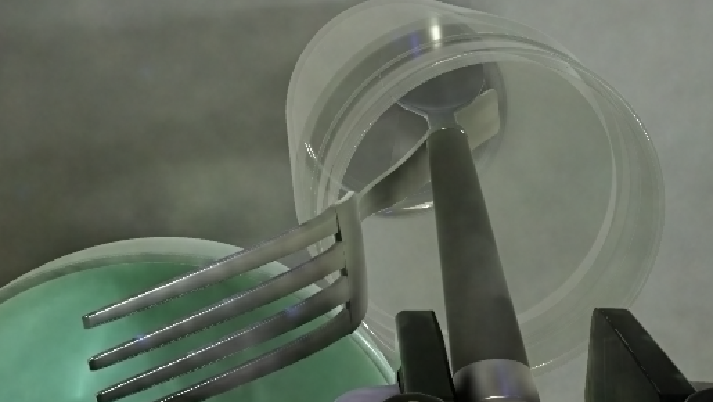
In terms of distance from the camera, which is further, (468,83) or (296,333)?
(296,333)

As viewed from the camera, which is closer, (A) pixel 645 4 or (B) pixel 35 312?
(B) pixel 35 312

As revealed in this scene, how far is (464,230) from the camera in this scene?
7.57 inches

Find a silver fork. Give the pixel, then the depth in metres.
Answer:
(353, 290), 0.157 metres

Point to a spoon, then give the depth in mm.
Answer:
(465, 230), 192 mm

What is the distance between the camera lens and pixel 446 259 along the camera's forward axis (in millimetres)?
188

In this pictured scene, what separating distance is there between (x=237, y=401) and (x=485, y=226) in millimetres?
154

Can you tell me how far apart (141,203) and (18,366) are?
2.57 inches

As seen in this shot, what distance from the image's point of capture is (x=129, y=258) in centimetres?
22.4

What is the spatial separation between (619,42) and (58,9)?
18.5 centimetres

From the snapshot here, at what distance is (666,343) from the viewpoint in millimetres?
331

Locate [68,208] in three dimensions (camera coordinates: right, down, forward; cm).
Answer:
(-9.6, 0.3, 29.6)

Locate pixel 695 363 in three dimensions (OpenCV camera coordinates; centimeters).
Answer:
(13.1, 6.3, 33.5)

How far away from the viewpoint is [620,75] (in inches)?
11.89

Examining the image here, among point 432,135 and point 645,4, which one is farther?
point 645,4

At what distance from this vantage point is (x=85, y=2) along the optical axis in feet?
0.92

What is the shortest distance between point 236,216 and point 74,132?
2.34 inches

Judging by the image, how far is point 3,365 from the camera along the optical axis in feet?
0.92

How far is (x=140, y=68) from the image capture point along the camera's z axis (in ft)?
0.94
